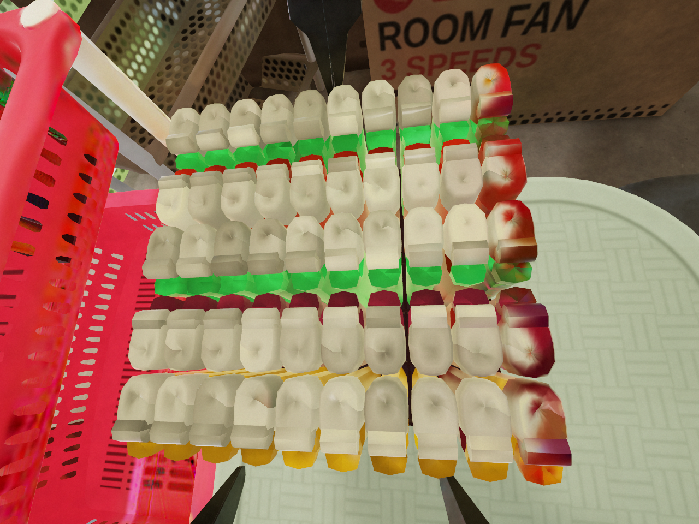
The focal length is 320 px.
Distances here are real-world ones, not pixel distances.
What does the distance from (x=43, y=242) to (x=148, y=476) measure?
394 millimetres

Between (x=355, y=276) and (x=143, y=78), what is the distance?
820 millimetres

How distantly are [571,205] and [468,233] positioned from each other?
0.214 metres

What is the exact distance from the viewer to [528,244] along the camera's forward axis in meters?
0.087

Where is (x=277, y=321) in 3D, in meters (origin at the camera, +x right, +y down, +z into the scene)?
(-0.022, 0.018, 0.099)

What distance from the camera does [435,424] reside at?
0.264ft

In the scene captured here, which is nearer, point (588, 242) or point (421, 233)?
point (421, 233)

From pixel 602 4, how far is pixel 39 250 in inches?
32.48

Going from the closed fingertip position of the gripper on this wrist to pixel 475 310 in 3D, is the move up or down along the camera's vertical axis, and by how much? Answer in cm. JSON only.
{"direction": "up", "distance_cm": 5.5}

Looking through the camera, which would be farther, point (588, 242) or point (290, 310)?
point (588, 242)

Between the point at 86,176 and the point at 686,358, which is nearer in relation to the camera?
the point at 686,358

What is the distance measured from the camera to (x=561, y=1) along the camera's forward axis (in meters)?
0.531

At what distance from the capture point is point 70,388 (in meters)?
0.459

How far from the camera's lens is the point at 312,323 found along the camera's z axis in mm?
92

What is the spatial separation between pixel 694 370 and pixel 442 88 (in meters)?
0.256

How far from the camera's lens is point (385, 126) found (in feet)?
0.356

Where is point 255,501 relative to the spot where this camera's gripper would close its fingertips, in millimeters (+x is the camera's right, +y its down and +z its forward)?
(-66, 106, 123)

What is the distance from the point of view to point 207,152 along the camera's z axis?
123 mm

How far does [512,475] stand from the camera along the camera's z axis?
21.0 cm

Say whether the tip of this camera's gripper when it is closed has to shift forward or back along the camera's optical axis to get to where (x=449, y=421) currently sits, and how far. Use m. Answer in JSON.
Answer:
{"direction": "back", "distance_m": 0.028}

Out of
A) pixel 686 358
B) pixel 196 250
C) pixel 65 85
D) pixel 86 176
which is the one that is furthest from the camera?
pixel 65 85

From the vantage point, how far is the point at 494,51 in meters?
0.623

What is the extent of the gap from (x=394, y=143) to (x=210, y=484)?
16.02 inches

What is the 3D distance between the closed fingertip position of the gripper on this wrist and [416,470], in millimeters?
143

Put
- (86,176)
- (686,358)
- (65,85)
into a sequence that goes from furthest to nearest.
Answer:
(65,85)
(86,176)
(686,358)

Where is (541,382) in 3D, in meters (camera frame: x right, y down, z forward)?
(0.048, 0.031, 0.080)

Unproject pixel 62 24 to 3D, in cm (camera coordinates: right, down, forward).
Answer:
(-18.7, -15.5, 20.7)
